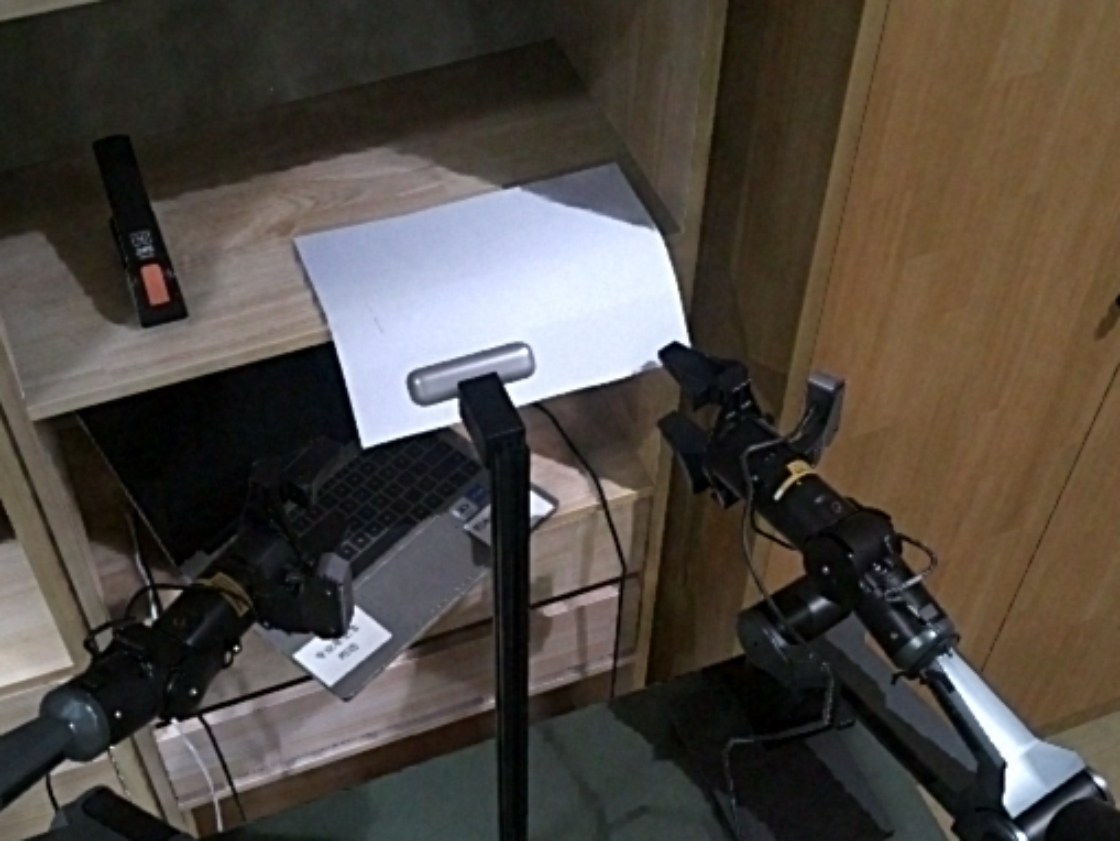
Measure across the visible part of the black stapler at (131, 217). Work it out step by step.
True span ≈ 15.8 cm
Opposite edges: (106, 136), (165, 323)
Span in the image = sqrt((165 - 106)^2 + (323 - 136)^2) = 196 px
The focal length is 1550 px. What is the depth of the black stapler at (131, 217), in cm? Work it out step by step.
Distance = focal length * true span / span in the image = 1550 * 15.8 / 196 = 124.9 cm
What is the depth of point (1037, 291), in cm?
142.9
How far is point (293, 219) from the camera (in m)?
1.34
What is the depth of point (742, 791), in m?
1.40
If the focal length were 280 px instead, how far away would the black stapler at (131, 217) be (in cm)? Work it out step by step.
Distance = focal length * true span / span in the image = 280 * 15.8 / 196 = 22.6 cm
